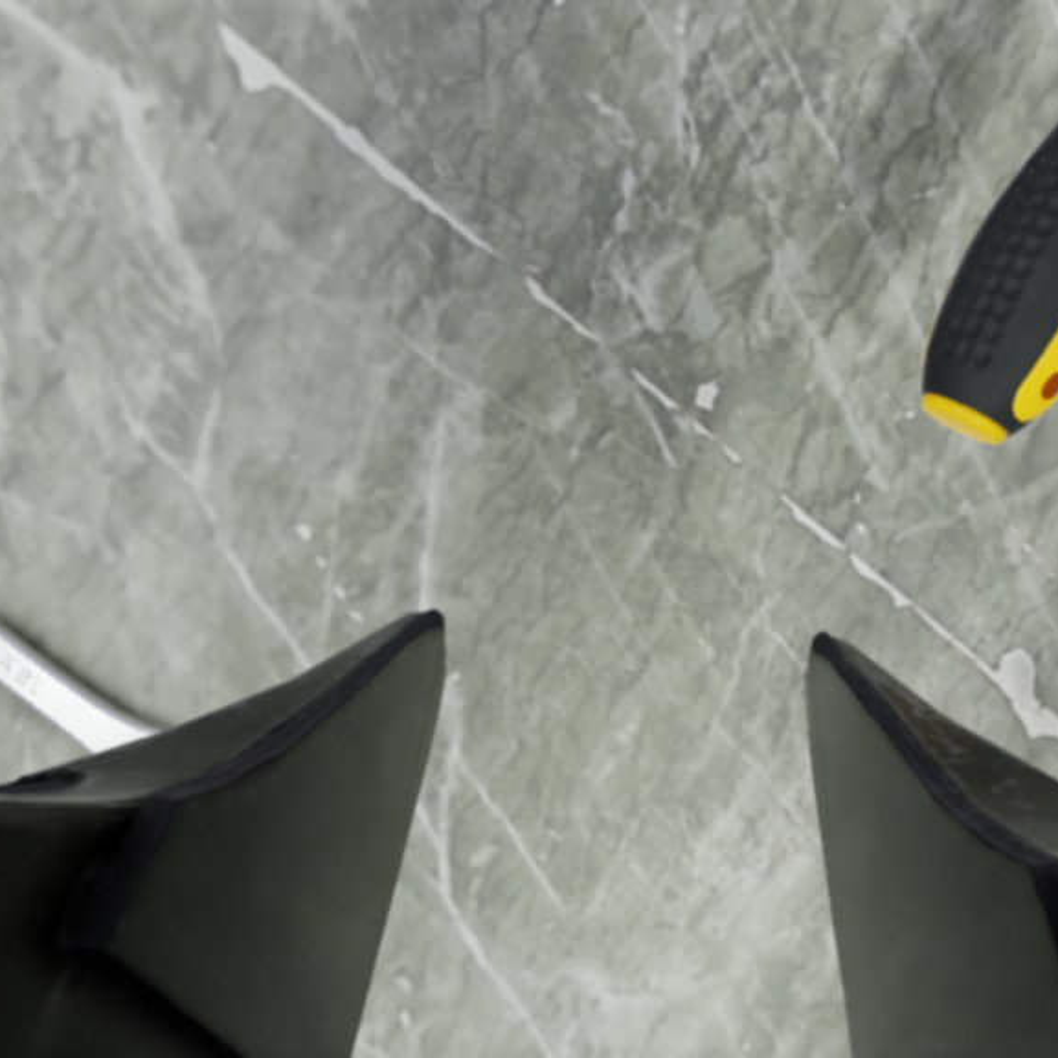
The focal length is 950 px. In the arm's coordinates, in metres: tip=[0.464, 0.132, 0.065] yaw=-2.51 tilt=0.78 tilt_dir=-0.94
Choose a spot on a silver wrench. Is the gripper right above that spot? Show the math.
Silver wrench: at (15, 662)
Going straight down, the gripper lands at: (647, 535)
Error right in the image ≈ -0.190 m
Error up in the image ≈ -0.046 m
Image right, in the arm's axes = (cos(yaw), sin(yaw)) = (cos(-2.51), sin(-2.51)) = (-0.807, -0.590)
Image up, in the arm's axes = (-sin(yaw), cos(yaw)) = (0.590, -0.807)
Move = error right × image right + error up × image up = -0.190 × (-0.807, -0.590) + (-0.046) × (0.590, -0.807) = (0.126, 0.149) m
New position = tip + move = (0.464, 0.132) + (0.126, 0.149) = (0.590, 0.281) m
Distance to move = √(0.126² + 0.149²) = 0.195 m
Lined up (within 0.02 m)? 0.195 ≥ 0.02, so no
